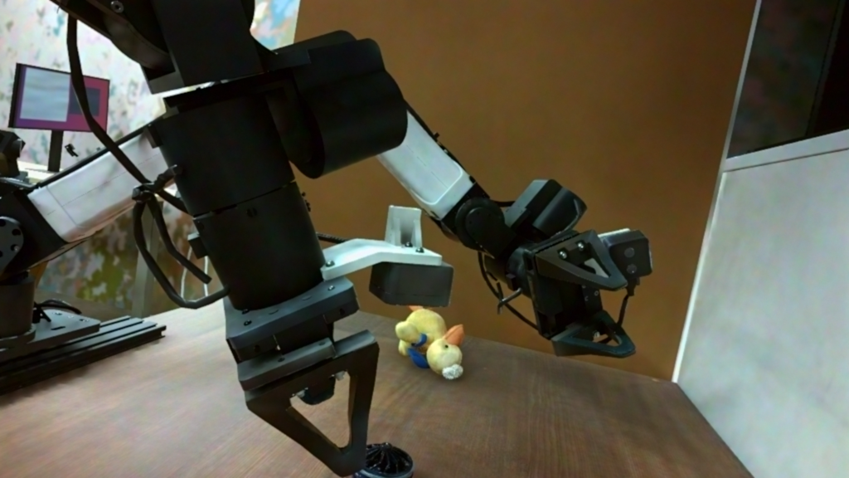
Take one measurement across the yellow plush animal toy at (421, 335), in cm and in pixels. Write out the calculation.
Physical size ~ 9.7 cm
Endpoints: (396, 325), (461, 352)
Apparent size = sqrt((461 - 396)**2 + (352 - 325)**2) = 70 px
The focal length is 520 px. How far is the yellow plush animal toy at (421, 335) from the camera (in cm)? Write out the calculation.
Depth = focal length * physical size / apparent size = 520 * 9.7 / 70 = 72.1 cm
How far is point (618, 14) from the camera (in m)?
0.78
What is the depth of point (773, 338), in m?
0.59
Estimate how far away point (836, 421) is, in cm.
45.3
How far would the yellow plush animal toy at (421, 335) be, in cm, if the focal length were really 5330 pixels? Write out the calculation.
Depth = focal length * physical size / apparent size = 5330 * 9.7 / 70 = 738.6 cm
